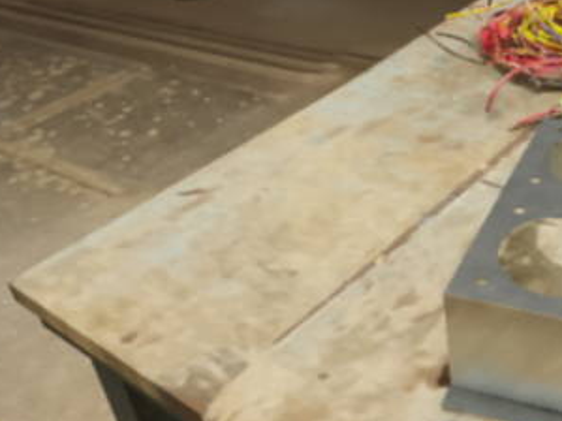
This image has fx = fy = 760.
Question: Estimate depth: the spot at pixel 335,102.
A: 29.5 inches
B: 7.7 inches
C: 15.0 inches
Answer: A

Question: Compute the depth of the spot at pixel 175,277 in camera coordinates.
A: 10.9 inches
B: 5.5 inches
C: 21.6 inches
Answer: C

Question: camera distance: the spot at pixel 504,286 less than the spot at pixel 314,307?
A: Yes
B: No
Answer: A

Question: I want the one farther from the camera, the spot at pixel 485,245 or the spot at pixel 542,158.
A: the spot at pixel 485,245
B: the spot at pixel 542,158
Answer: B

